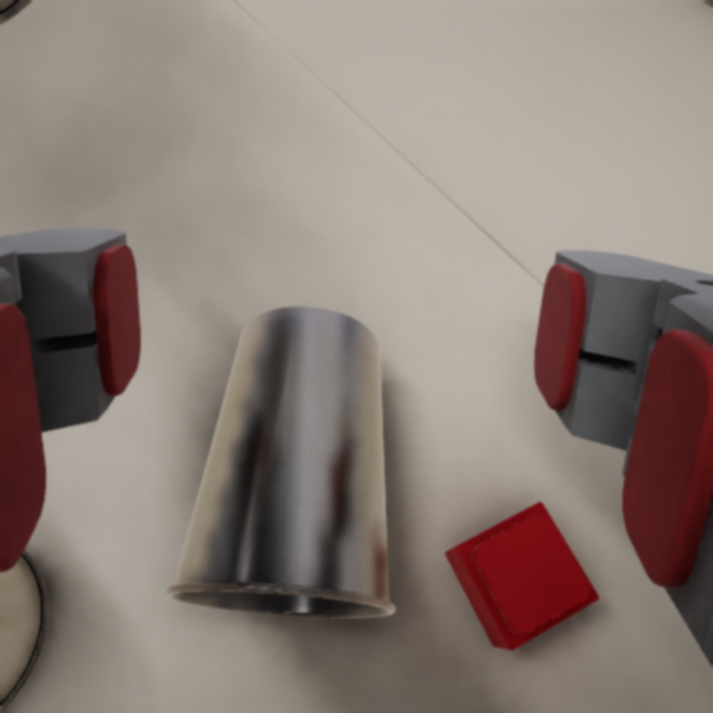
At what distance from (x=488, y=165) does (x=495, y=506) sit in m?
0.152

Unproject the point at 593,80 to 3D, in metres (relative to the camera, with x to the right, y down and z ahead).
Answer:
(0.118, -0.138, 0.285)

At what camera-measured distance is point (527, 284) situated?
9.25 inches

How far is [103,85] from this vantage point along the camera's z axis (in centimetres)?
27.0

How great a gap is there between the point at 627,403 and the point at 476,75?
0.226m

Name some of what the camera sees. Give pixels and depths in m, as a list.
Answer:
- silver cup (288,461): 0.146 m
- small red block (543,575): 0.167 m

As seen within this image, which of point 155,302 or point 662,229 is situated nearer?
point 155,302

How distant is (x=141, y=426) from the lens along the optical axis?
0.204 m

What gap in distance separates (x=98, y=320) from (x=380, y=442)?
0.087 meters

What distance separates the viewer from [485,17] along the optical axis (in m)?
0.301

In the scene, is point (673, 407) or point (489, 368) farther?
point (489, 368)

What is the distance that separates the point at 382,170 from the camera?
0.840 ft

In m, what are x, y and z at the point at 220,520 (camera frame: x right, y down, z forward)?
(-0.034, 0.041, 0.142)

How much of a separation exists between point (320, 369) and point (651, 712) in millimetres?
145

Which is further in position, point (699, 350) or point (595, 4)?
point (595, 4)

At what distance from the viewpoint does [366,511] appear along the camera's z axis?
5.90 inches

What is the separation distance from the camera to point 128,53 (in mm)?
279

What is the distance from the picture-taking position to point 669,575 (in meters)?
0.068
